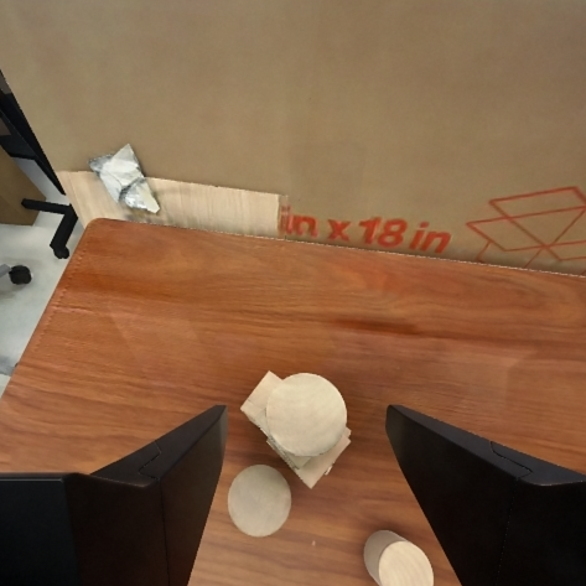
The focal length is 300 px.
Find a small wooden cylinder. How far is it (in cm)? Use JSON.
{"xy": [397, 570], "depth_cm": 16.0}
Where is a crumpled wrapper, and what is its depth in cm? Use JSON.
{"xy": [117, 170], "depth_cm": 27.3}
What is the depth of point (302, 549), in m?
0.188
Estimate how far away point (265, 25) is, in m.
0.185
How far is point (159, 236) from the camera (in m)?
0.283
